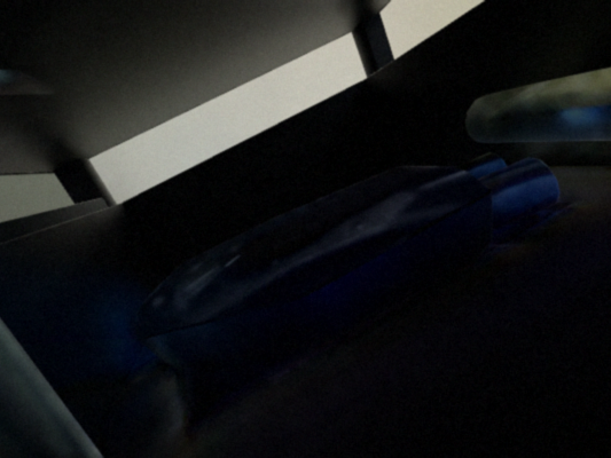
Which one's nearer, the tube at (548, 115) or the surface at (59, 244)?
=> tube at (548, 115)
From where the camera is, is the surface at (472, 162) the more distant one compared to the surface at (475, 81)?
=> no
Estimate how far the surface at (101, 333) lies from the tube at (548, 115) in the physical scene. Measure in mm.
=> 244
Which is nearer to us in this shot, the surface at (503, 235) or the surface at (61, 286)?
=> surface at (503, 235)
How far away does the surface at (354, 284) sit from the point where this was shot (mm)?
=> 107
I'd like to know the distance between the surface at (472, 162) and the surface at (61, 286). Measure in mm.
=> 220
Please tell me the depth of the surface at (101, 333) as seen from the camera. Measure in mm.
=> 173
